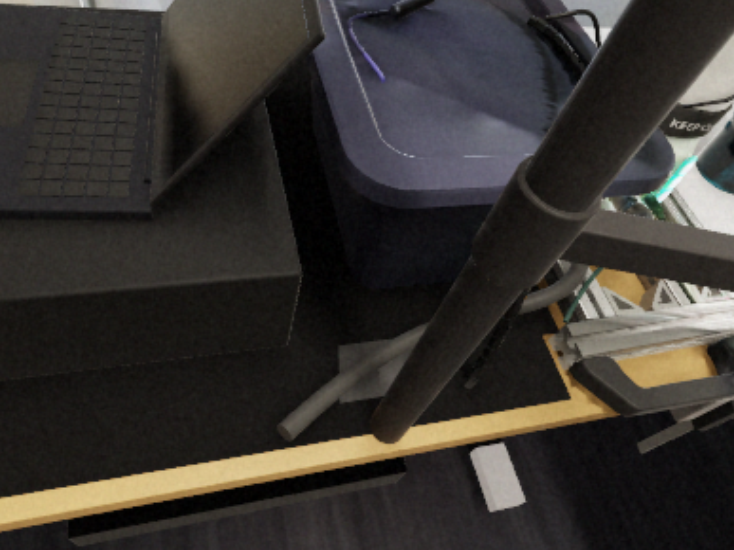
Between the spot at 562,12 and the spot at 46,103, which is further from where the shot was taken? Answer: The spot at 562,12.
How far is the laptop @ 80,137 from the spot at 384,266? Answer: 299 millimeters.
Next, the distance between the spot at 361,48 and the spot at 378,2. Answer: 98 millimeters.
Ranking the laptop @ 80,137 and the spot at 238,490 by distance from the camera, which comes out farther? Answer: The spot at 238,490.
